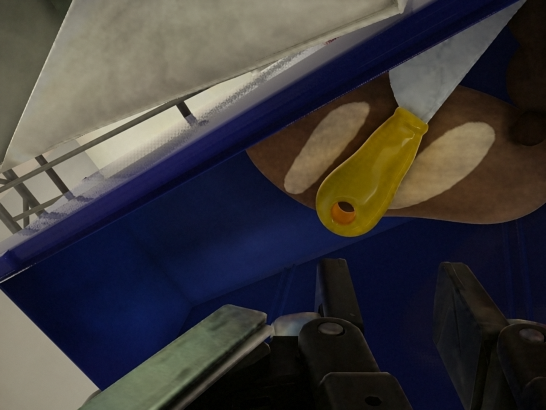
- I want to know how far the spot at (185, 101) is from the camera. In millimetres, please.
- 1190 millimetres.
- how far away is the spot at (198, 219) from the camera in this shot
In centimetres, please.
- 35.2 centimetres.
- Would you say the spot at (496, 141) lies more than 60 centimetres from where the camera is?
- No.
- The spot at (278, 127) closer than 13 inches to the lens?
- Yes.
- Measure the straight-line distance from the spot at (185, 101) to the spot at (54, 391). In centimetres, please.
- 55.3 centimetres.
